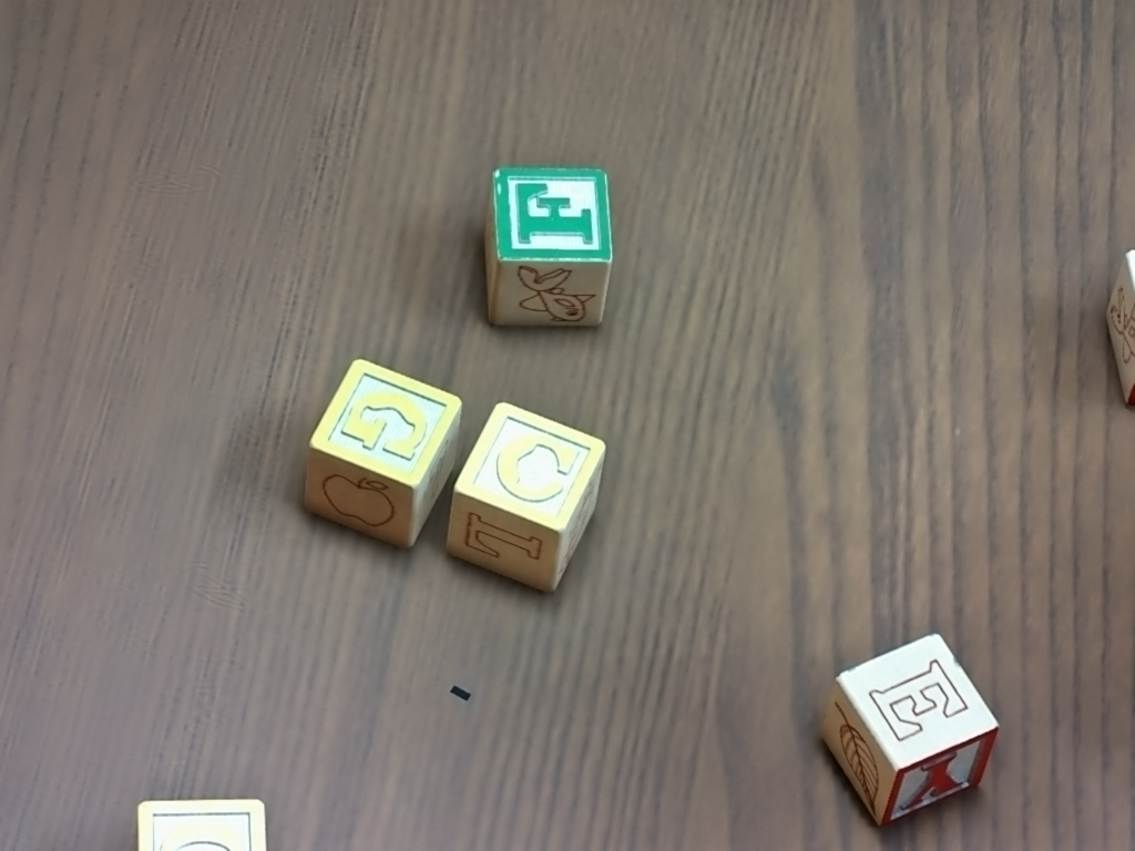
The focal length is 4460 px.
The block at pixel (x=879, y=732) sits 108.3 centimeters from the camera.
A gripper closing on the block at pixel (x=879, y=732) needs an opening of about 4.0 centimeters.
